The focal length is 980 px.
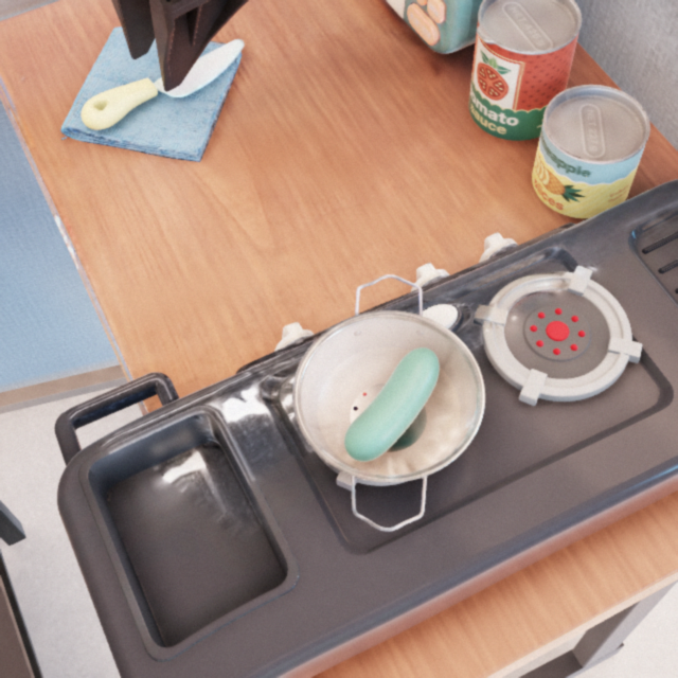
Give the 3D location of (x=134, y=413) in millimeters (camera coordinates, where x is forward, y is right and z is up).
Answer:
(1384, -291, -106)

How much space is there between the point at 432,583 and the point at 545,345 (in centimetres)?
14.8

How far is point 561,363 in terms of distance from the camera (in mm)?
536

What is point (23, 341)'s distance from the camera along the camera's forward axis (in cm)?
129.3

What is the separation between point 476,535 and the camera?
489 mm

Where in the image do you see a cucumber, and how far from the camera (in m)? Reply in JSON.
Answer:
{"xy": [402, 405], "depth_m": 0.493}

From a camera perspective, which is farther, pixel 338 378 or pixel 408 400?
pixel 338 378

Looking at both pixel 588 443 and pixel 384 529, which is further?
pixel 588 443

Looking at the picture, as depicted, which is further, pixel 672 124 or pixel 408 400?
pixel 672 124

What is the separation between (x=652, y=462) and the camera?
505mm

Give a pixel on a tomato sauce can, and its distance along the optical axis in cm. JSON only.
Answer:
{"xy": [488, 104], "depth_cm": 65.8}

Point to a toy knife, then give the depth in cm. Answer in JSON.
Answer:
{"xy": [202, 73], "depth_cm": 70.3}

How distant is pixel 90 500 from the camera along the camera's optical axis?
50.3 cm

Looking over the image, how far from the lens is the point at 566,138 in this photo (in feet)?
2.01

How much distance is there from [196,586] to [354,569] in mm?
89

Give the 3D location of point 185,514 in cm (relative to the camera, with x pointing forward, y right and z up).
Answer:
(53.2, -8.4, -9.6)

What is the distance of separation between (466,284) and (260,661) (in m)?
0.24

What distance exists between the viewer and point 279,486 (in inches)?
19.89

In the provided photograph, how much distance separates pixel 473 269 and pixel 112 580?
26.8 centimetres

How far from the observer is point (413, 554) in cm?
48.5
